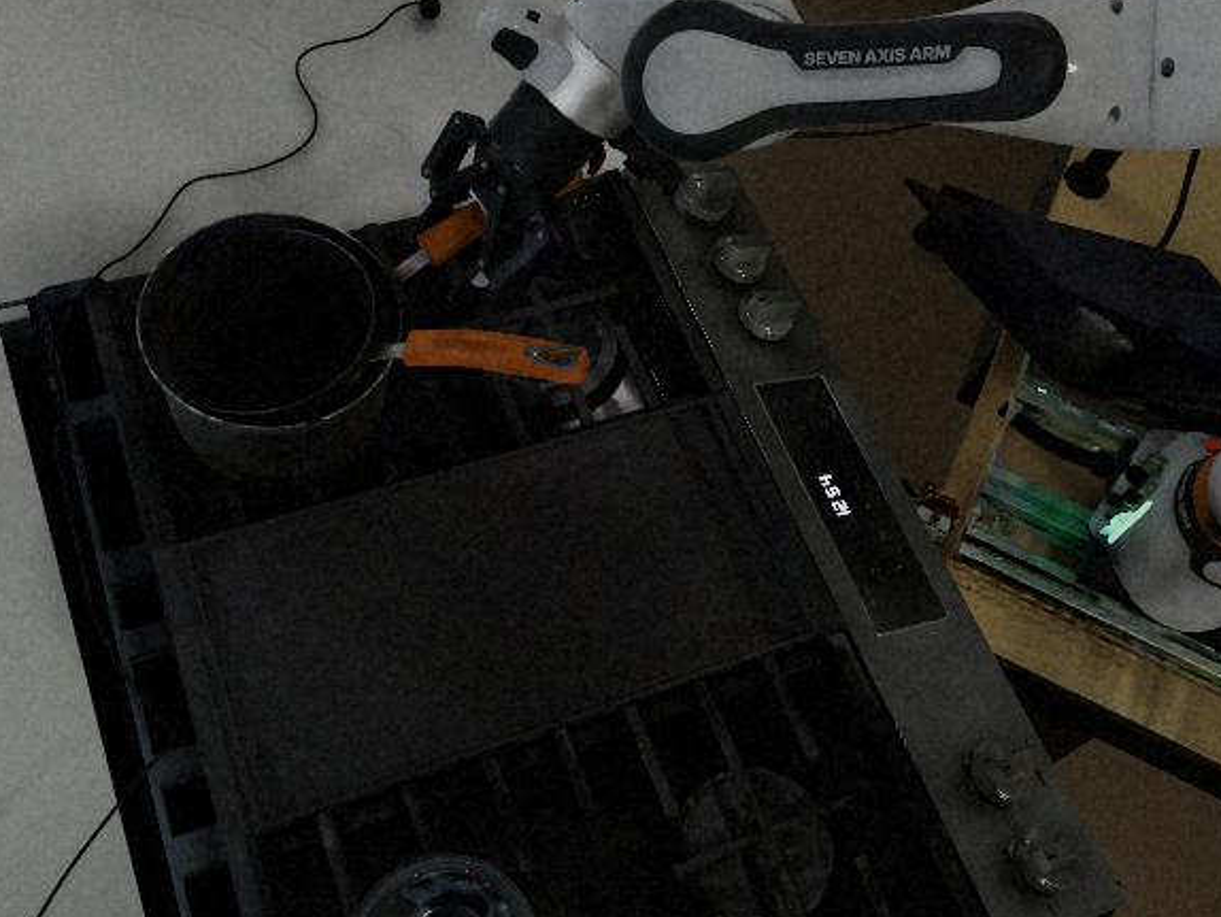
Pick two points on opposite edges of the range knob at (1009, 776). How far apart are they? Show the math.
Physical size ~ 5.1 cm
Edges: (1009, 742), (1009, 805)
Apparent size = 805 - 742 = 63 px
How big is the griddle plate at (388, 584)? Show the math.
Physical size ~ 49.4 cm
Edges: (189, 697), (795, 528)
Apparent size = sqrt((795 - 189)**2 + (697 - 528)**2) = 629 px
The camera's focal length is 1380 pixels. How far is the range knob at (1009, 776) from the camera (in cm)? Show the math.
Depth = focal length * physical size / apparent size = 1380 * 5.1 / 63 = 111.7 cm
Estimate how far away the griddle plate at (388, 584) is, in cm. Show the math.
Depth = focal length * physical size / apparent size = 1380 * 49.4 / 629 = 108.4 cm
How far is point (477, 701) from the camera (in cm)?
103.5
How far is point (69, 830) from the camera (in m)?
0.973
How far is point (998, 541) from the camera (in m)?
1.390
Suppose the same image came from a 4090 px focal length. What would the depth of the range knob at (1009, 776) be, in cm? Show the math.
Depth = focal length * physical size / apparent size = 4090 * 5.1 / 63 = 331.1 cm
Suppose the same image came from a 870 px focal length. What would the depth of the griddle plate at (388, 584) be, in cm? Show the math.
Depth = focal length * physical size / apparent size = 870 * 49.4 / 629 = 68.3 cm
